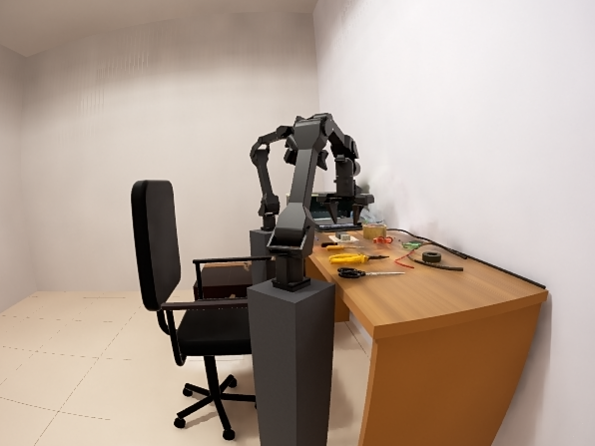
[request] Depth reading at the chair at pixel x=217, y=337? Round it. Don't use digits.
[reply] ninety-three centimetres
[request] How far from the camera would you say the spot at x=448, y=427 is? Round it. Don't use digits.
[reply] fifty-five centimetres
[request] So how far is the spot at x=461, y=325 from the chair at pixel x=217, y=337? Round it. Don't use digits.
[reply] seventy-four centimetres
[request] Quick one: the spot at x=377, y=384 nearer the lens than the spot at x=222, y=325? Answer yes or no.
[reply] yes
